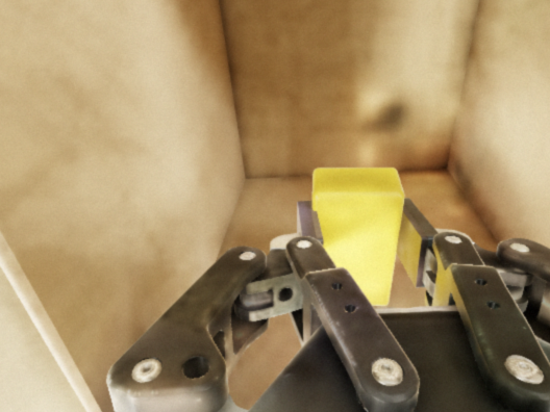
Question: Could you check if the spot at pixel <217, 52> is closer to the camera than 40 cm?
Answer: yes

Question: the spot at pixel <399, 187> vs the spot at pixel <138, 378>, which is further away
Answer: the spot at pixel <399, 187>

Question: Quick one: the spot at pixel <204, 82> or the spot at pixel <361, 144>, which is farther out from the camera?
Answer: the spot at pixel <361, 144>

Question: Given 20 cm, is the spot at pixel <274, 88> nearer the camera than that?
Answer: no

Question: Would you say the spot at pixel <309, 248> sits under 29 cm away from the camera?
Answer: yes

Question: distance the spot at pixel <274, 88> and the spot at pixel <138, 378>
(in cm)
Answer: 28.6 cm

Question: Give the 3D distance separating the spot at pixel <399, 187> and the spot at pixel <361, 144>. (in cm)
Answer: 20.9 cm

